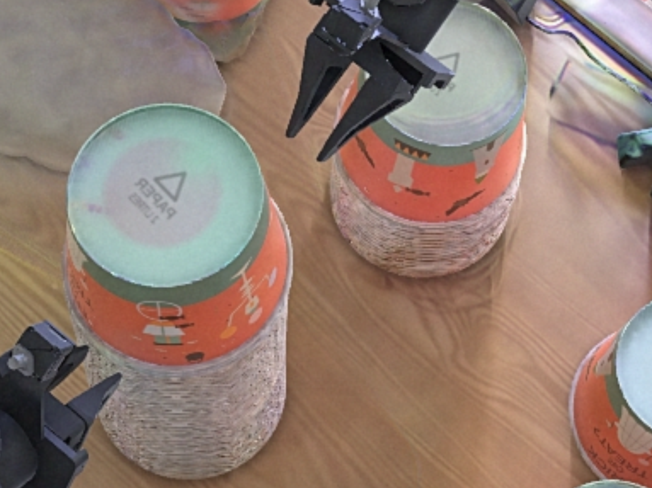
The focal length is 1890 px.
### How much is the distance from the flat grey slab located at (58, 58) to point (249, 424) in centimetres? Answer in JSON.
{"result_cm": 39}

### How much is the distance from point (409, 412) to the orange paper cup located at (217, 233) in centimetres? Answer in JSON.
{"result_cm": 47}

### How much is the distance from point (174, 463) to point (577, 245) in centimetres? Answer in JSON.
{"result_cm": 42}

